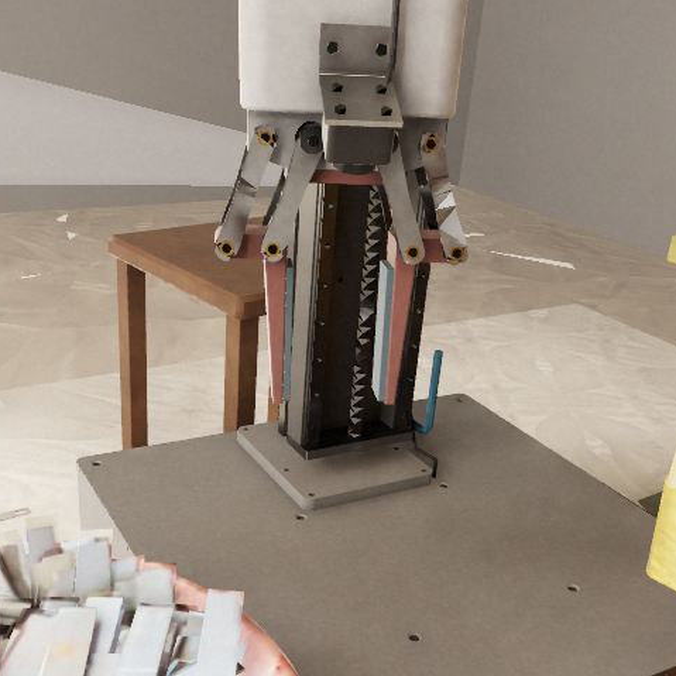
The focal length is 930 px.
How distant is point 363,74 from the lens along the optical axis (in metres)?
0.36

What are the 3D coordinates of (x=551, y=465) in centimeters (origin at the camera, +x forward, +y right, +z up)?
(113.6, 26.2, -15.8)

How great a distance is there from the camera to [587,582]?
2.961ft

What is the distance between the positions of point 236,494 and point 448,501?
23.7 centimetres

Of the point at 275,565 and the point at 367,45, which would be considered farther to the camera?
the point at 275,565

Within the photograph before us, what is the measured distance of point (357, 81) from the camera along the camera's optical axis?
0.35 metres

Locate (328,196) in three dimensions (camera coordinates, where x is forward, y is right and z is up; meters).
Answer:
(0.915, -0.010, 0.133)

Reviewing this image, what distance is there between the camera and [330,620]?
814mm

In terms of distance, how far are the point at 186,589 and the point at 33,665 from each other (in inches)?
4.61

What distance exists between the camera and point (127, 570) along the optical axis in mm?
586

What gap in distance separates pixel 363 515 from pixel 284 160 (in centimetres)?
66.8

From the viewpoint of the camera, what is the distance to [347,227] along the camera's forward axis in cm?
98.1

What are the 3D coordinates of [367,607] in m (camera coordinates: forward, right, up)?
(0.836, 0.028, -0.250)

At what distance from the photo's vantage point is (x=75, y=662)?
482mm

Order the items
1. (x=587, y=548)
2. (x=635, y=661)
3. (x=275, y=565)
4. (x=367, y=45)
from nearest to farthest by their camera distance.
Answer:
(x=367, y=45) → (x=635, y=661) → (x=275, y=565) → (x=587, y=548)

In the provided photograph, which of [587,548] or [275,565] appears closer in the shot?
[275,565]

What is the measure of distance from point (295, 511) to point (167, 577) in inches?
16.28

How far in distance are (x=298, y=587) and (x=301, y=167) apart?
570 millimetres

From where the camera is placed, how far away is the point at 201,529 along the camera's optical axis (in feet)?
3.08

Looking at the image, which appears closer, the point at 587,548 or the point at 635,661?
the point at 635,661

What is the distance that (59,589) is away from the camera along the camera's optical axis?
1.844ft

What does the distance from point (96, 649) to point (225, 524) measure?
1.464 feet

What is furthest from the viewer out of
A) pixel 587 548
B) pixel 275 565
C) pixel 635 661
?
pixel 587 548
